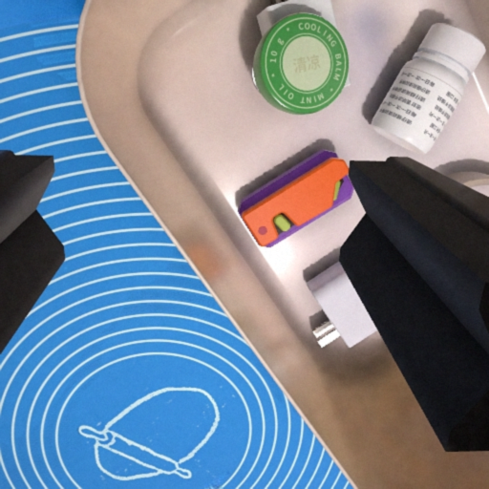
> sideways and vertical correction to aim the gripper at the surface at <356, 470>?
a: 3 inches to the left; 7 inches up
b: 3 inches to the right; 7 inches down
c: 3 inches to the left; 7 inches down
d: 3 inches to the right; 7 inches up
b
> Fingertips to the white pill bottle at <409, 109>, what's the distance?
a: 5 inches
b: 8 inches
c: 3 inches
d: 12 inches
b
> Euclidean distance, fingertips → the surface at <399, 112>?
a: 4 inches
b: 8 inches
b
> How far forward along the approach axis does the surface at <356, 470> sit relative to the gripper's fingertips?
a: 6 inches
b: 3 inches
b
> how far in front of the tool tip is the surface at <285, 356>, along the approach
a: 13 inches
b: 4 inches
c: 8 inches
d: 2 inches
b
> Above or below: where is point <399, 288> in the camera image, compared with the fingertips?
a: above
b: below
b
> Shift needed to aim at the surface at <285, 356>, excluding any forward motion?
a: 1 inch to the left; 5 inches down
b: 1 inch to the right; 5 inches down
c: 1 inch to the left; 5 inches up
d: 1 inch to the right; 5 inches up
b
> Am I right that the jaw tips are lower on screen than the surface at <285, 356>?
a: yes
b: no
b
